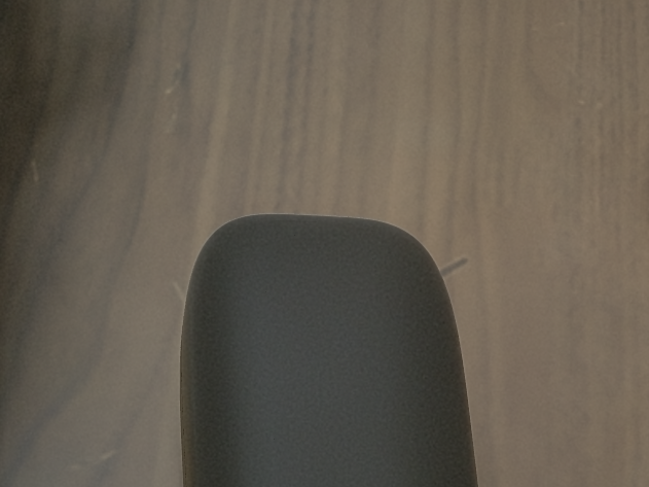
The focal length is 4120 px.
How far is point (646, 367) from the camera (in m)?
1.053
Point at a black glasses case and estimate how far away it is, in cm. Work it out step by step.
Position in the image: (274, 476)
Edges: (180, 403), (467, 403)
Span in pixels = 467 - 180 = 287 px
Physical span ≈ 6.8 cm
Depth = focal length × physical span / span in pixels = 4120 × 6.8 / 287 = 97.6 cm
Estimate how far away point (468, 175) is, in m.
1.098
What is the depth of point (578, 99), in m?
1.128
